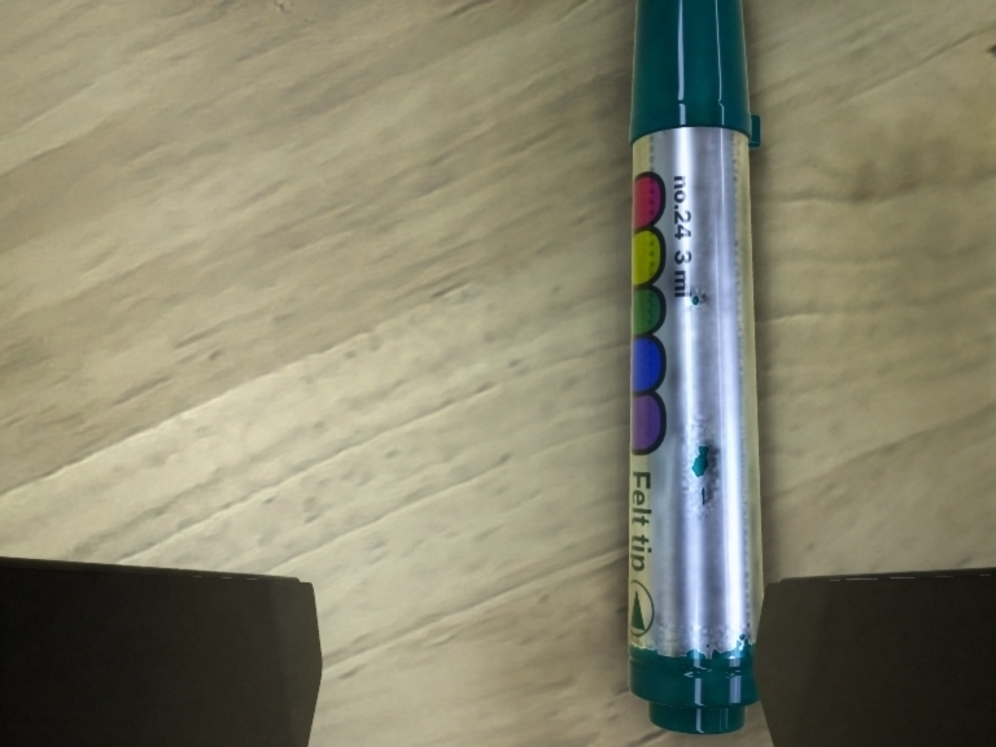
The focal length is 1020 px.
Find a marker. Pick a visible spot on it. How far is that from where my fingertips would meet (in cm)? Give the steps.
Where the fingertips would meet: pixel (538, 621), depth ~ 9.9 cm
Marker: pixel (687, 173), depth ~ 14.5 cm
Forward = object depth - fingertip depth = 14.5 - 9.9 = 4.6 cm
Right of the fingertips ~ 2.3 cm
Down from the fingertips ~ -5.3 cm
Distance = sqrt(forward**2 + right**2 + down**2) = sqrt(4.6**2 + 2.3**2 + (-5.3)**2) = 7.4 cm
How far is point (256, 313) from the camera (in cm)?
16.9
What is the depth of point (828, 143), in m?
0.162
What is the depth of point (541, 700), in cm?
16.1
